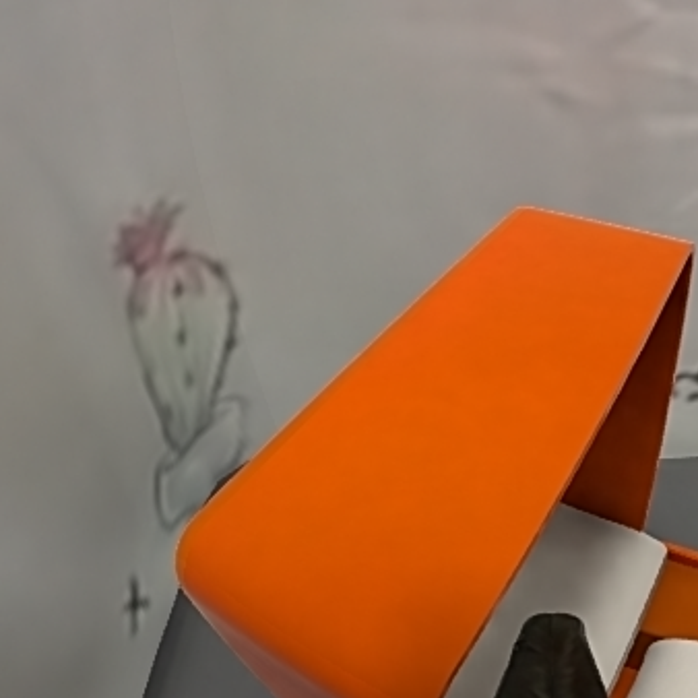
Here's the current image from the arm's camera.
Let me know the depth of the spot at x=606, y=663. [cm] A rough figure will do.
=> 14 centimeters
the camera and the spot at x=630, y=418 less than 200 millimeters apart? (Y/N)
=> Y
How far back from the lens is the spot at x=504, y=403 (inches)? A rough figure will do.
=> 3 inches
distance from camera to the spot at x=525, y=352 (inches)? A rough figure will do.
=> 3 inches
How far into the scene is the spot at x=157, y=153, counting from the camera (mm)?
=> 188 millimeters
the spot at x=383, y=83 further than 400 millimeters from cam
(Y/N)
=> N
